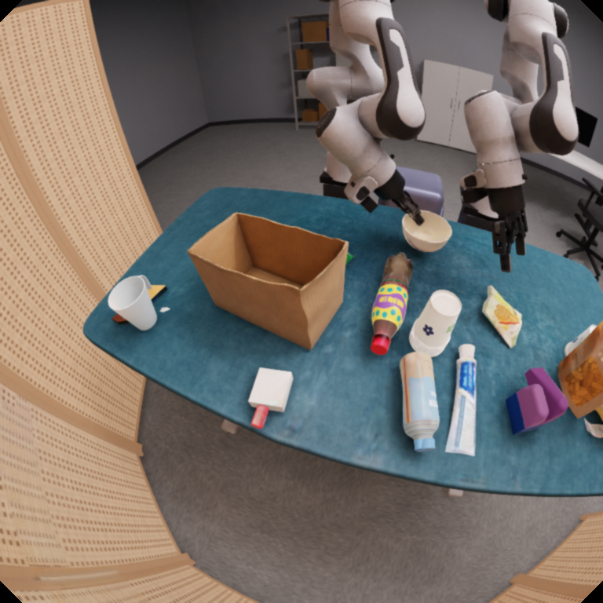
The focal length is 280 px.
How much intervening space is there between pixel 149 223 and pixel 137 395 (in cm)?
83.4

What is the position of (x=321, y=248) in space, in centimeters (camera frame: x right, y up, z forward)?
(3.5, 9.4, 49.5)

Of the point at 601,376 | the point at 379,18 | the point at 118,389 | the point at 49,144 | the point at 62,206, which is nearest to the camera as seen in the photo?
the point at 601,376

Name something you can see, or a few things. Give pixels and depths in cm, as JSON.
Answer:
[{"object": "cream bowl", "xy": [434, 227], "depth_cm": 64.0}, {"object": "cardboard box", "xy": [275, 274], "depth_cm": 63.7}, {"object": "mug", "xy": [135, 290], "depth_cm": 54.9}, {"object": "blue-capped bottle", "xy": [419, 390], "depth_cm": 39.0}]

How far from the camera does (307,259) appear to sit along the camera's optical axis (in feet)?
1.771

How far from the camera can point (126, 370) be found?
3.578ft

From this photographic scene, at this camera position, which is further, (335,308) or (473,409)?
(335,308)

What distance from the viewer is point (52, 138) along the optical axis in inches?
22.74

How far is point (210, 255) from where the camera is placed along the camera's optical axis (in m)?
0.531

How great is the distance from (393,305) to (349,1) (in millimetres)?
618

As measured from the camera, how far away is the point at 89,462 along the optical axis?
2.085 feet

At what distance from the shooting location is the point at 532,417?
320 mm

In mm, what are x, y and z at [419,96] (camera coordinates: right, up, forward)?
(212, 369, 384)

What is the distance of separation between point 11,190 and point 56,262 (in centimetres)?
30.9

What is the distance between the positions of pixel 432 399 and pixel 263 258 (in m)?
0.440

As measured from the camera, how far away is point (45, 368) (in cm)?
61.5

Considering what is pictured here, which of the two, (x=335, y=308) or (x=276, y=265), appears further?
(x=276, y=265)

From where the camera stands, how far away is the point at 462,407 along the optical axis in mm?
397
